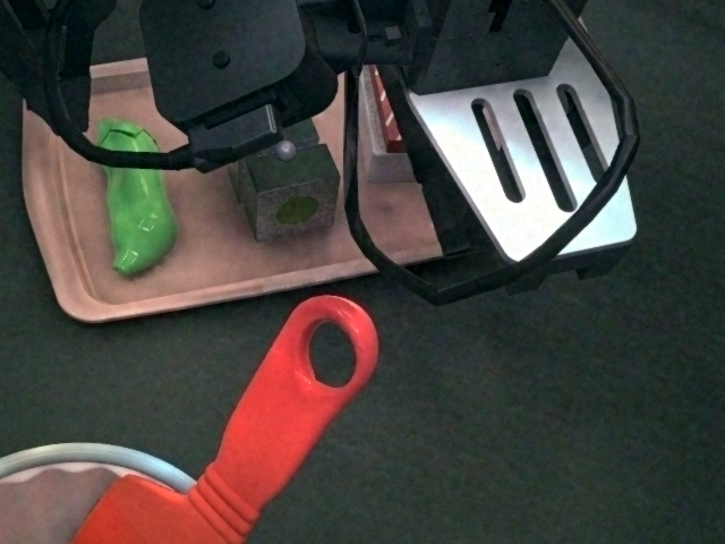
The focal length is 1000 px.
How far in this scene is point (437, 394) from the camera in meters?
0.424

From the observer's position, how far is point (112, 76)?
0.489 m

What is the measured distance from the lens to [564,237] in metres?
0.235

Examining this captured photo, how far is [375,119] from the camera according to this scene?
1.559ft

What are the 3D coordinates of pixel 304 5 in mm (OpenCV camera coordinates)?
(-16, -73, 274)

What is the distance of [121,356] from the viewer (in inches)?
16.37

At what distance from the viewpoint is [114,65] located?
49.3 cm

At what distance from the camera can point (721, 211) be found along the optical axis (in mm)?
501

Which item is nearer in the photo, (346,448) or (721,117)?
(346,448)

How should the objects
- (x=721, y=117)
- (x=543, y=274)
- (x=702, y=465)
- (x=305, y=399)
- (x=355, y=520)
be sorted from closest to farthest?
(x=305, y=399)
(x=543, y=274)
(x=355, y=520)
(x=702, y=465)
(x=721, y=117)

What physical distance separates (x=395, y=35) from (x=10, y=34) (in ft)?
0.515

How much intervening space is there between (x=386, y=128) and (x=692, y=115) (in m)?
0.184

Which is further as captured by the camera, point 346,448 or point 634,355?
point 634,355

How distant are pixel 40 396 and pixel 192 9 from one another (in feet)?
0.626

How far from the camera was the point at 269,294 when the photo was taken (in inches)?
17.40

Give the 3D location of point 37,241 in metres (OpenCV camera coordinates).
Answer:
(-0.141, -0.013, 0.430)

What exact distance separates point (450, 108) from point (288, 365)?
4.34 inches
